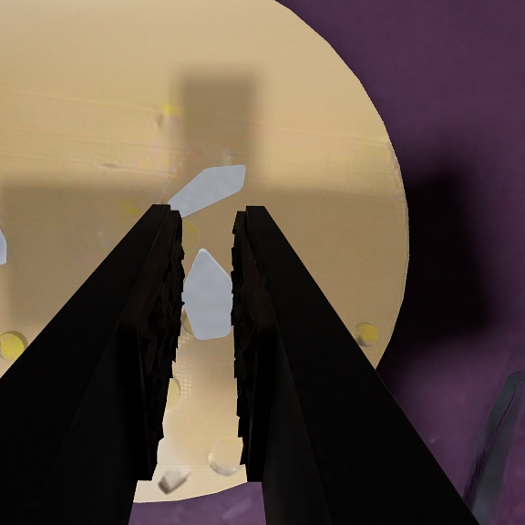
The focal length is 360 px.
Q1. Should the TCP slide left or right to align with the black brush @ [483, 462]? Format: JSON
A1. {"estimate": "right"}

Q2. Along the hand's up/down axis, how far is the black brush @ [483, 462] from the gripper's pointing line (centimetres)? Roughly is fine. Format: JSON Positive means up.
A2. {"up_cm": -10}

